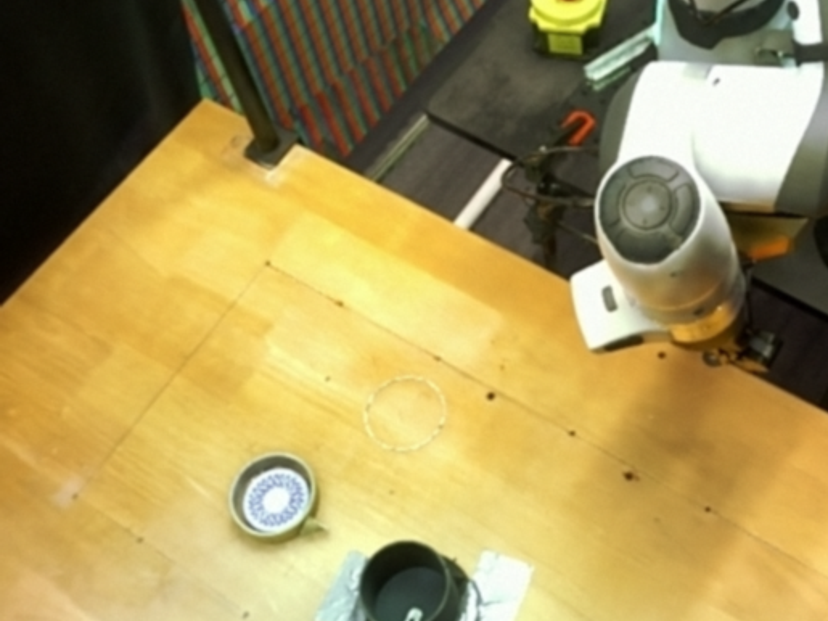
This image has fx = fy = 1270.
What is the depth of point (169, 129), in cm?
164.5
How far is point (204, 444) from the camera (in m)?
1.255
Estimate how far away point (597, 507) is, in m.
1.173
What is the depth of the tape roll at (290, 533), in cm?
116.1
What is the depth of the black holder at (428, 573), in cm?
113.6
